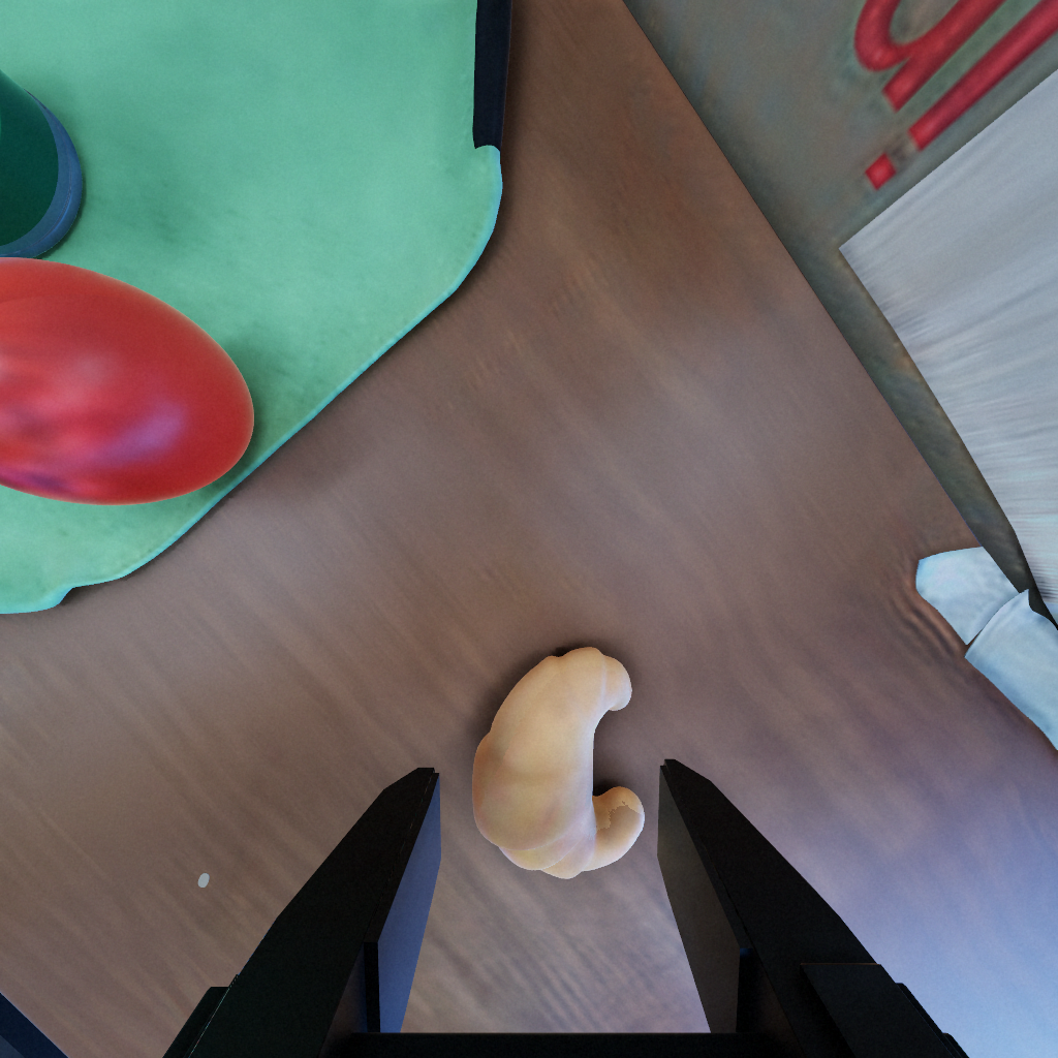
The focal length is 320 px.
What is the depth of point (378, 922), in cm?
4.6
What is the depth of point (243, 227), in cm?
8.8
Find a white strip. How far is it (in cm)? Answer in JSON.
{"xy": [1021, 672], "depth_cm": 10.2}
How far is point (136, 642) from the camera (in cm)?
9.7
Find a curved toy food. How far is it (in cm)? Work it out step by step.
Pixel: (560, 822)
Endpoints: (543, 659), (565, 879)
Size in the image = √((565 - 543)² + (879 - 659)²) = 221 px
Actual size ≈ 5.7 cm
Distance from the camera = focal length · actual size / size in the image = 320 · 5.7 / 221 = 8.3 cm
